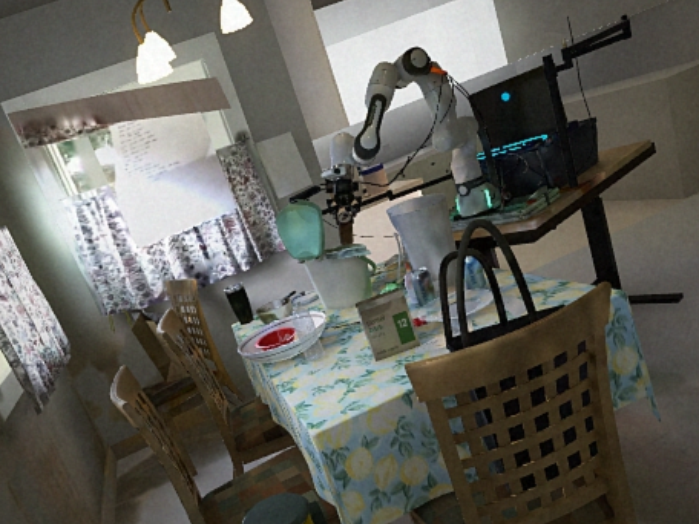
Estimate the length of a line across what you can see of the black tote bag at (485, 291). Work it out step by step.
Actual size ~ 22.8 cm
Edge pixels: (444, 328), (517, 264)
Size in the image = sqrt((517 - 444)**2 + (328 - 264)**2) = 97 px
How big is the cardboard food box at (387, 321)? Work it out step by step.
Actual size ~ 17.4 cm
Edge pixels: (378, 295), (398, 353)
Size in the image = sqrt((398 - 378)**2 + (353 - 295)**2) = 61 px
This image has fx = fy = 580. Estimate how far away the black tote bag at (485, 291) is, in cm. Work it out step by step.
Distance from the camera = focal length * actual size / size in the image = 580 * 22.8 / 97 = 136.3 cm
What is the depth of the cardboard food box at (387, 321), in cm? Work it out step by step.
Distance from the camera = focal length * actual size / size in the image = 580 * 17.4 / 61 = 165.4 cm
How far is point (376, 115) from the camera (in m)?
2.206
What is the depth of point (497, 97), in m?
2.525
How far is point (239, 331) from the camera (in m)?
2.509
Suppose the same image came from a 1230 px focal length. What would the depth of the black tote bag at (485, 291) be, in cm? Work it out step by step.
Distance from the camera = focal length * actual size / size in the image = 1230 * 22.8 / 97 = 289.1 cm
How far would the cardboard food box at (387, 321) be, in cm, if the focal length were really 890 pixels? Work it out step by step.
Distance from the camera = focal length * actual size / size in the image = 890 * 17.4 / 61 = 253.9 cm
